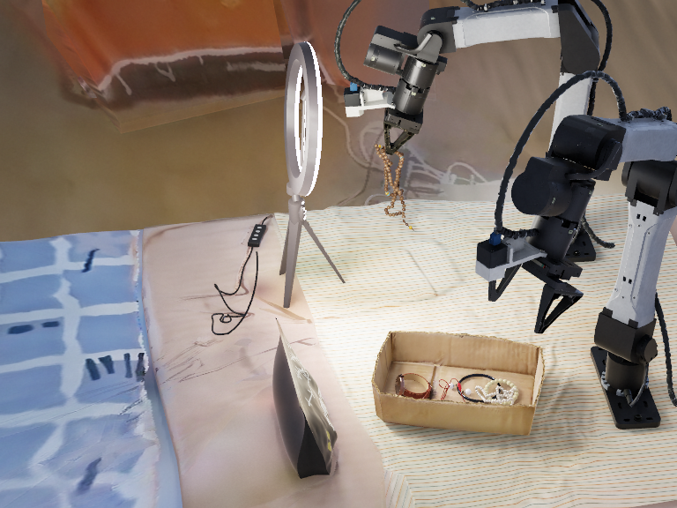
Which is the closer of the two, the brown bead necklace at (395,188) or the ring light at (308,156)? Return JSON.
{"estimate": "ring light"}
Which is the closer of the two, the wristwatch at (416,377) or the surface at (549,304)? Return JSON.
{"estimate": "surface at (549,304)"}
Which is nearer to the camera, would you say: the surface at (569,227) or the brown cardboard box at (420,352)? Return JSON.
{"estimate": "surface at (569,227)"}
